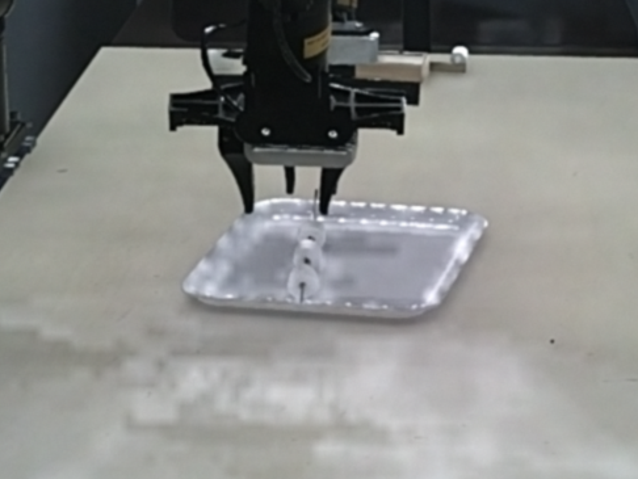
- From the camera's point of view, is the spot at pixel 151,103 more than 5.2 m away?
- Nope
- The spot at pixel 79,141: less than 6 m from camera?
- Yep
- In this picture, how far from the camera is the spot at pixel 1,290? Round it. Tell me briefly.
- 2.2 m from the camera.
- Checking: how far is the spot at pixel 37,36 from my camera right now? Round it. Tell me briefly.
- I'd say 4.1 m.
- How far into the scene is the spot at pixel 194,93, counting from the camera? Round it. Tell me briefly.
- About 2.1 m from the camera.
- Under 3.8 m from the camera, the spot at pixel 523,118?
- Yep
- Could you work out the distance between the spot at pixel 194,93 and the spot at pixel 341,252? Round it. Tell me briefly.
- Roughly 0.3 m in a straight line.
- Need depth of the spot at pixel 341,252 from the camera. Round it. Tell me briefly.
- It's about 2.3 m away.
